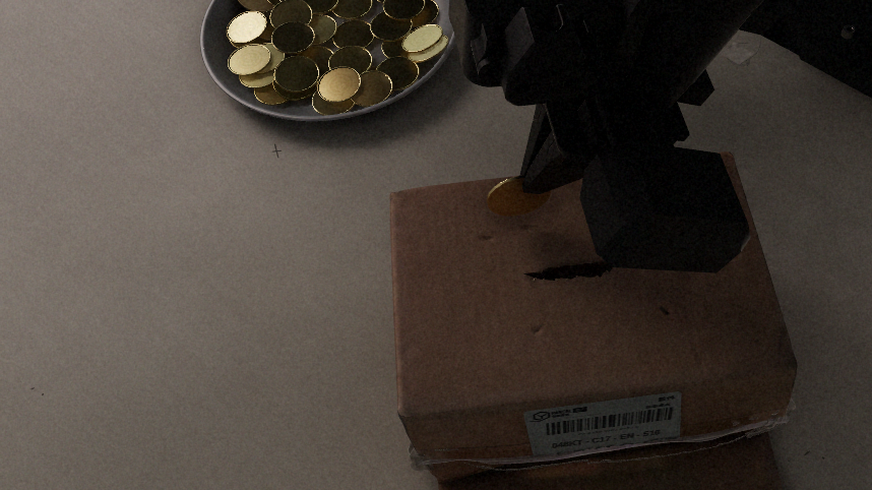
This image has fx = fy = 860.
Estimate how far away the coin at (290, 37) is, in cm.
66.0
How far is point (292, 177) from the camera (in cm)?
61.0
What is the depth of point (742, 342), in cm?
42.0
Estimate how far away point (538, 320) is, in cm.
42.8
